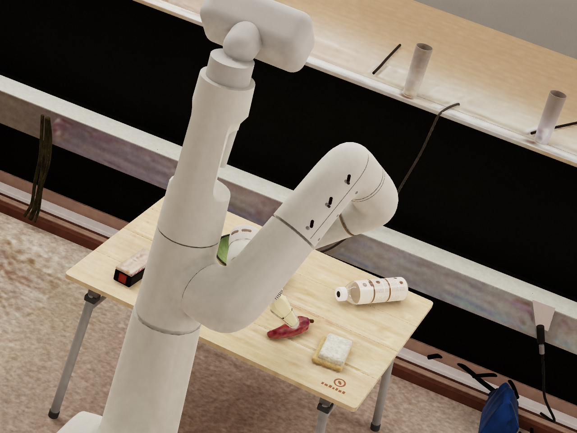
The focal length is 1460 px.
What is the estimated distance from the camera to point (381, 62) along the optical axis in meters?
4.320

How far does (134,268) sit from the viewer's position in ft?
12.061

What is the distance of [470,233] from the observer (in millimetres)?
4307

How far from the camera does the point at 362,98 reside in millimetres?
4253

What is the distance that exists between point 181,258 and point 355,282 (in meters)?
0.865

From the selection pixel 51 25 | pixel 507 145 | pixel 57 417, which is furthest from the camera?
pixel 51 25

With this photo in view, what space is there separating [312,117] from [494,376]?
96.8 centimetres

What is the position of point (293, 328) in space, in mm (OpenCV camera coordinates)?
(13, 272, 3559)

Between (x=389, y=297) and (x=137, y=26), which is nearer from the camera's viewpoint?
(x=389, y=297)

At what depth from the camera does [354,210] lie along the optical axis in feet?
10.548

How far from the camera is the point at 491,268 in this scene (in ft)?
14.102

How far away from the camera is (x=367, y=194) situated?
3.129 metres

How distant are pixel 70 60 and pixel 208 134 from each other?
66.59 inches

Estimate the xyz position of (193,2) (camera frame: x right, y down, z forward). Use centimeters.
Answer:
(-28.5, -64.2, 437.5)

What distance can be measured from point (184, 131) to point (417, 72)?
79.9 cm

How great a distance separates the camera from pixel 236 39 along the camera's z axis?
2928mm
